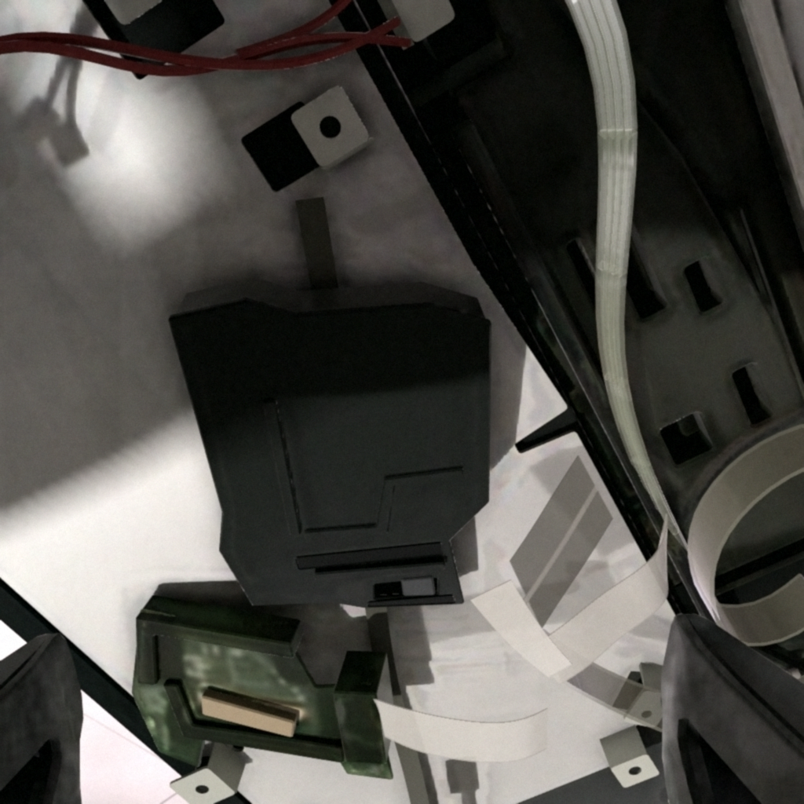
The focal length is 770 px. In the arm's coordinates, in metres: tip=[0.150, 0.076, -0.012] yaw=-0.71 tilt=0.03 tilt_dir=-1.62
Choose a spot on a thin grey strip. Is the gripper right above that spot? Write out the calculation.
Thin grey strip: at (322, 255)
Going straight down, the gripper lands at: (362, 442)
Offset right in the image ≈ -0.006 m
Offset up in the image ≈ 0.032 m
Image right, in the arm's axes = (cos(yaw), sin(yaw)) = (cos(-0.71), sin(-0.71)) = (0.758, -0.652)
Image up, in the arm's axes = (-sin(yaw), cos(yaw)) = (0.652, 0.758)
Move = offset right × image right + offset up × image up = -0.006 × (0.758, -0.652) + 0.032 × (0.652, 0.758) = (0.016, 0.028) m
New position = tip + move = (0.150, 0.076) + (0.016, 0.028) = (0.166, 0.104) m
Length of the move = √(0.016² + 0.028²) = 0.032 m
Lined up (within 0.02 m)? 0.032 ≥ 0.02, so no
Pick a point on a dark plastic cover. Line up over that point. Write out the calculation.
Dark plastic cover: at (363, 380)
Going straight down, the gripper lands at: (362, 442)
Offset right in the image ≈ 0.000 m
Offset up in the image ≈ 0.015 m
Image right, in the arm's axes = (cos(yaw), sin(yaw)) = (cos(-0.71), sin(-0.71)) = (0.758, -0.652)
Image up, in the arm's axes = (-sin(yaw), cos(yaw)) = (0.652, 0.758)
Move = offset right × image right + offset up × image up = 0.000 × (0.758, -0.652) + 0.015 × (0.652, 0.758) = (0.010, 0.011) m
New position = tip + move = (0.150, 0.076) + (0.010, 0.011) = (0.160, 0.087) m
Length of the move = √(0.010² + 0.011²) = 0.015 m
Already lined up (within 0.02 m)? 0.015 < 0.02, so yes
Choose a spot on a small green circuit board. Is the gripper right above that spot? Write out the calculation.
Small green circuit board: at (178, 661)
Going straight down, the gripper lands at: (362, 442)
Offset right in the image ≈ -0.044 m
Offset up in the image ≈ -0.063 m
Image right, in the arm's axes = (cos(yaw), sin(yaw)) = (cos(-0.71), sin(-0.71)) = (0.758, -0.652)
Image up, in the arm's axes = (-sin(yaw), cos(yaw)) = (0.652, 0.758)
Move = offset right × image right + offset up × image up = -0.044 × (0.758, -0.652) + (-0.063) × (0.652, 0.758) = (-0.074, -0.019) m
New position = tip + move = (0.150, 0.076) + (-0.074, -0.019) = (0.076, 0.057) m
Length of the move = √((-0.074)² + (-0.019)²) = 0.076 m
Lined up (within 0.02 m)? 0.076 ≥ 0.02, so no
